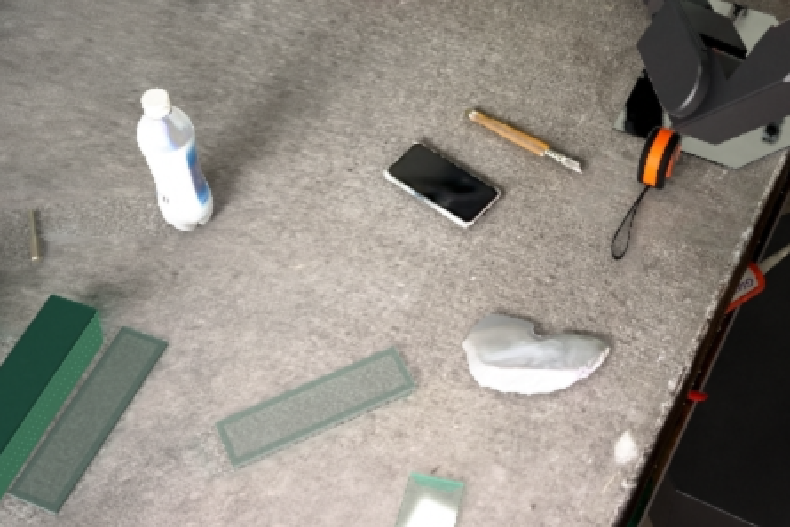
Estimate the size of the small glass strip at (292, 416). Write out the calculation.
True size ≈ 22.3 cm
Edges: (223, 446), (406, 367)
Apparent size = √((406 - 223)² + (446 - 367)²) = 199 px
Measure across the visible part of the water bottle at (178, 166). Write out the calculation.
True size ≈ 5.6 cm
Edges: (153, 175), (198, 160)
Apparent size = √((198 - 153)² + (175 - 160)²) = 47 px
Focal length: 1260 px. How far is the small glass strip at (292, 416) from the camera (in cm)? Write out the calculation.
Depth = focal length × true size / apparent size = 1260 × 22.3 / 199 = 141.2 cm
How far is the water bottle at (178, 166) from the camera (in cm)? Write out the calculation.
Depth = focal length × true size / apparent size = 1260 × 5.6 / 47 = 150.1 cm
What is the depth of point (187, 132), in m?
1.481
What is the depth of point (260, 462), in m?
1.396
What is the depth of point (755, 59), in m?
1.366
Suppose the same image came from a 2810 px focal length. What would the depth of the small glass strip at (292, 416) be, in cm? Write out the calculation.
Depth = focal length × true size / apparent size = 2810 × 22.3 / 199 = 314.9 cm
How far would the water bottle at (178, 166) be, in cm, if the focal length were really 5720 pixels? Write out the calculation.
Depth = focal length × true size / apparent size = 5720 × 5.6 / 47 = 681.5 cm
